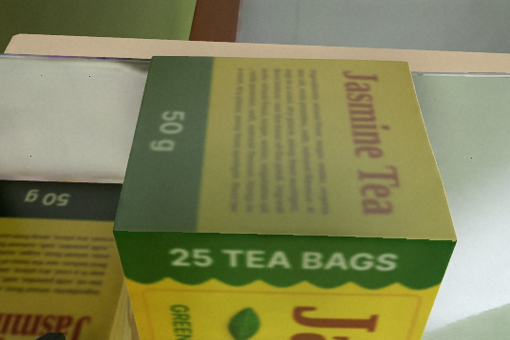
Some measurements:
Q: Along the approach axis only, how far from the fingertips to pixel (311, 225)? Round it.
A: approximately 1 cm
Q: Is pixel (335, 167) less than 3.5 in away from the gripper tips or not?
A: yes
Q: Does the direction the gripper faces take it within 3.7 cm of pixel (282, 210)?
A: yes
